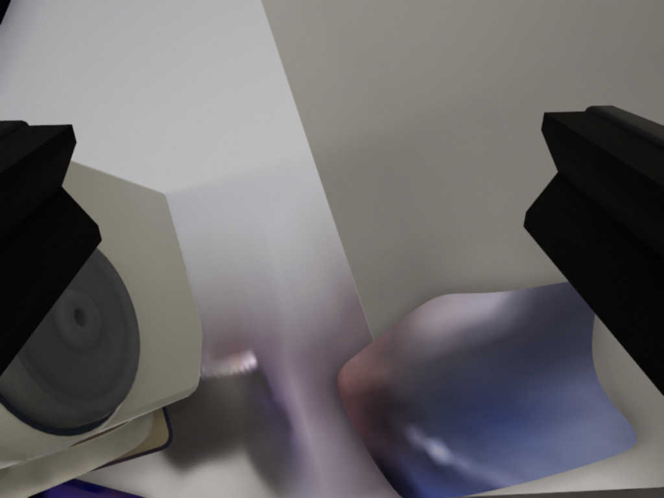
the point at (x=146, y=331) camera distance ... 30.4 centimetres.
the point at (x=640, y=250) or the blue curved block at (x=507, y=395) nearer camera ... The point at (x=640, y=250).
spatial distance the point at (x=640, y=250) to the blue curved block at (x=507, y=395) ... 26.3 centimetres.
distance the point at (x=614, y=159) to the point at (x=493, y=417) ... 27.3 centimetres.
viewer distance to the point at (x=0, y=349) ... 6.4 centimetres.
